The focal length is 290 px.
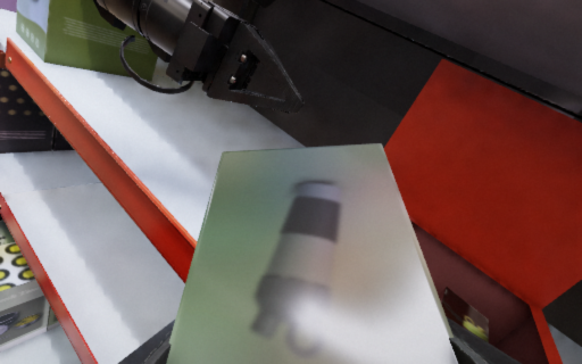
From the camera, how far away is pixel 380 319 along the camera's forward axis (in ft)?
0.24

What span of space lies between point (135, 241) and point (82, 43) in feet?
1.39

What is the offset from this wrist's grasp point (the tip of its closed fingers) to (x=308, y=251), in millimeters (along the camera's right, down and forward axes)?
(1, -23, 0)

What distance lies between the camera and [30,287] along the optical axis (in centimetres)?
61.3

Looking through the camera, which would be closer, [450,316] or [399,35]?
[450,316]

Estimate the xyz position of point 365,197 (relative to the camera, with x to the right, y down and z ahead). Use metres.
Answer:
(0.027, 0.006, 0.103)

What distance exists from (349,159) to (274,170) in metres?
0.03

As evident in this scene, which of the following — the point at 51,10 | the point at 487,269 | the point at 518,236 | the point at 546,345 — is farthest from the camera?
the point at 51,10

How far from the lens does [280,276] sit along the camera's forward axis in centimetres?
8.4

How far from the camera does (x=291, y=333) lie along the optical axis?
7.2 centimetres

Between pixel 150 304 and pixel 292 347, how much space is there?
607mm

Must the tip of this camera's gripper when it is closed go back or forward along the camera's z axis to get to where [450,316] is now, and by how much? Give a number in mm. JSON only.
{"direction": "forward", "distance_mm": 170}

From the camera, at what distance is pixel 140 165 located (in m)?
0.38

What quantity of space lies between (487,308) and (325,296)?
0.33m

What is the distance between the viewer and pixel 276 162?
12.0 centimetres

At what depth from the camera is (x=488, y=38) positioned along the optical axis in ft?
1.46

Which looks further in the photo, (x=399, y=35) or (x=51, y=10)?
(x=399, y=35)

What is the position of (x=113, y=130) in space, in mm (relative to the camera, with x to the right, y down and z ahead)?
(-264, -77, 424)

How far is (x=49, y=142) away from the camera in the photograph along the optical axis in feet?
2.56

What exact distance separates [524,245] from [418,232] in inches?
3.85

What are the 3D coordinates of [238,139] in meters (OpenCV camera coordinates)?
(-0.113, -0.091, 0.612)

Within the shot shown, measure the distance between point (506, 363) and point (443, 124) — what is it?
293mm

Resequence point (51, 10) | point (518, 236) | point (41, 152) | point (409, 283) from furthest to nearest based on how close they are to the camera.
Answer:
point (41, 152) > point (51, 10) > point (518, 236) > point (409, 283)

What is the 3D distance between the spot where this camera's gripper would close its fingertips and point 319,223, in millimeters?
33

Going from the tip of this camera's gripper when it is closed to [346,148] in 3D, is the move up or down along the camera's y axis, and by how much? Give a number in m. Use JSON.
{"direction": "up", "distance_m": 0.060}

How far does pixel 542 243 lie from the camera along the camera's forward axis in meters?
0.28

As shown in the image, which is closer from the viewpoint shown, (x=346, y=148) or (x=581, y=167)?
(x=346, y=148)
